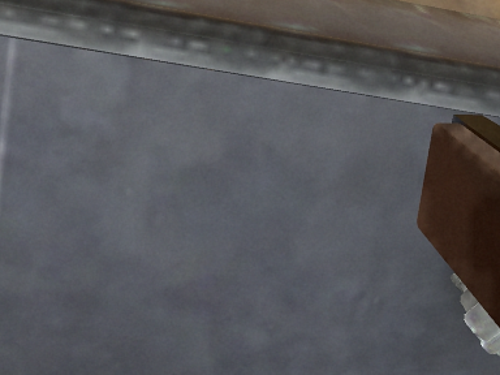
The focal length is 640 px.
> Is point (x=499, y=336) on the gripper's right or left side?
For point (x=499, y=336), it's right.
> how much left or right till im lined up with point (x=469, y=306)
For point (x=469, y=306): 14.3 cm right.
> how far ahead of the gripper tips is point (x=499, y=336) along its axis
Roughly 15.2 cm.
> Estimate the distance between the camera and point (x=469, y=306).
Estimated at 28.7 cm.
